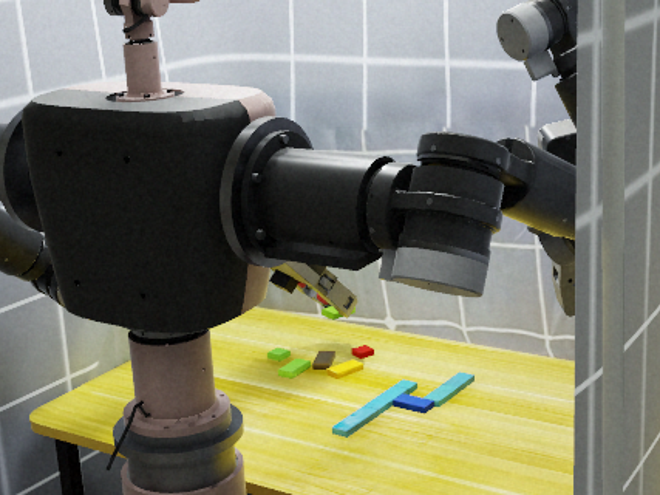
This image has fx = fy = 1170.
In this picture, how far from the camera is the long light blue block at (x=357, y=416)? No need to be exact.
6 feet
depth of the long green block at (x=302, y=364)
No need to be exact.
7 feet
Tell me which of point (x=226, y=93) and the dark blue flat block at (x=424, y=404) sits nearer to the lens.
Point (x=226, y=93)
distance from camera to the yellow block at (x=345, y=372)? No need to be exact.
6 feet
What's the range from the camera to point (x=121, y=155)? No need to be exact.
4 feet
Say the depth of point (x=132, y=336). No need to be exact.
5 feet
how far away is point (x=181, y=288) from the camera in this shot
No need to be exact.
4 feet
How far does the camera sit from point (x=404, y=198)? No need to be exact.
4 feet
